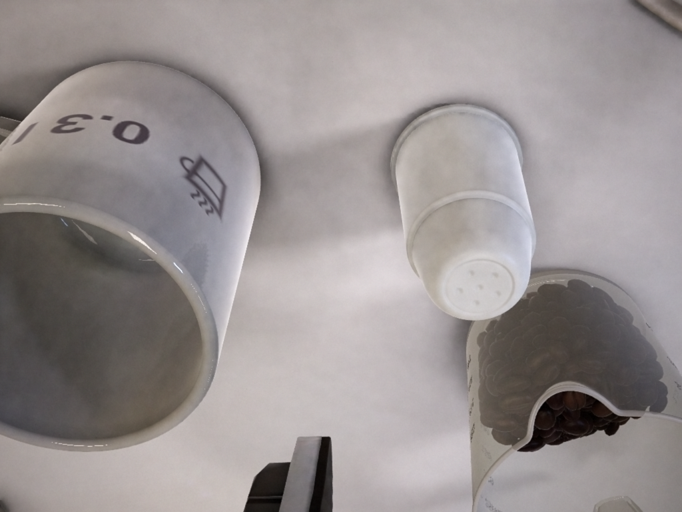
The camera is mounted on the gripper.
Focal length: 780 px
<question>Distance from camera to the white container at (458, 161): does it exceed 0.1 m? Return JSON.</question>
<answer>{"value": true}</answer>
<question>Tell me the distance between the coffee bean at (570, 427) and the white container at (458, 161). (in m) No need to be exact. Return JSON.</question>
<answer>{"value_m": 0.11}</answer>
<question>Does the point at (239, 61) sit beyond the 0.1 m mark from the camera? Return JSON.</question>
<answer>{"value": true}</answer>
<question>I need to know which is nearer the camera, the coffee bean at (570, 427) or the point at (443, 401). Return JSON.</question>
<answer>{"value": "coffee bean at (570, 427)"}</answer>
